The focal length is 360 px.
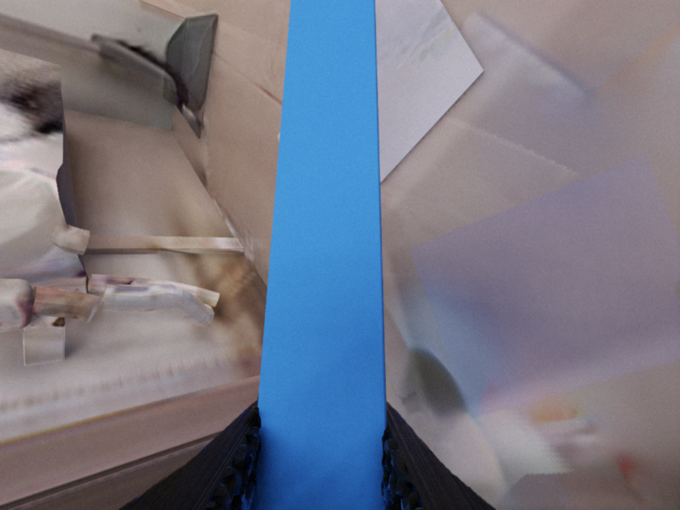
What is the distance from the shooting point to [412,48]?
0.393 meters

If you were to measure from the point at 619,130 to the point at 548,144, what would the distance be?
0.047m

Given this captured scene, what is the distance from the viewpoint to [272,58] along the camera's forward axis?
2.076 ft

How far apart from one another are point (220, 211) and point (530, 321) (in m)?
0.698

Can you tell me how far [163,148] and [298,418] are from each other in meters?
1.097

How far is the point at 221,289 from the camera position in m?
0.617

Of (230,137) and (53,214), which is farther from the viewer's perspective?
(230,137)

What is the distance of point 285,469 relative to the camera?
0.235 feet

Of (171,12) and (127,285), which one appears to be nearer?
(127,285)

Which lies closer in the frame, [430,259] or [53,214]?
[430,259]

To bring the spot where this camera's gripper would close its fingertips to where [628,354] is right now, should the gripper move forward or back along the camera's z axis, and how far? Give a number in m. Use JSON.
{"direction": "forward", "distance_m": 0.158}

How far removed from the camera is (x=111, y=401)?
398 mm

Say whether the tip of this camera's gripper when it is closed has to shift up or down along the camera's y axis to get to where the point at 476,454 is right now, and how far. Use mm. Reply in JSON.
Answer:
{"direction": "down", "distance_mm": 149}

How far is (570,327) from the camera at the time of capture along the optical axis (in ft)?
0.920

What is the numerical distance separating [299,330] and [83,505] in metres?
0.422

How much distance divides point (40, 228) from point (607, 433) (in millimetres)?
570

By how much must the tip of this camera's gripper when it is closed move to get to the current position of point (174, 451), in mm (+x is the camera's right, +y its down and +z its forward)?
(-171, 167, 284)

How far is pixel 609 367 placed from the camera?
0.262 m

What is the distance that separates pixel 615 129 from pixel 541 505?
12.03 inches

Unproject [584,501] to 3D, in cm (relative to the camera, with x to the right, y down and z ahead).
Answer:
(18.9, 19.1, 27.5)

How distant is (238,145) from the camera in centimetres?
74.5

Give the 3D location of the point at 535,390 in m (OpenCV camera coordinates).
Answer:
(0.165, 0.115, 0.301)

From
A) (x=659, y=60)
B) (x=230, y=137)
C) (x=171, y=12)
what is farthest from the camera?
(x=171, y=12)

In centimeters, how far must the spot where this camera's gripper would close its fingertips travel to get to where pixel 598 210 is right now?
27.2

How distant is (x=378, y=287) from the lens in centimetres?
8.4

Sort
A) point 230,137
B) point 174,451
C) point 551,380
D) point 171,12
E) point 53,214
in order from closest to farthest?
1. point 551,380
2. point 174,451
3. point 53,214
4. point 230,137
5. point 171,12

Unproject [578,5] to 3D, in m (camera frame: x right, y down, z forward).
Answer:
(0.183, -0.192, 0.274)
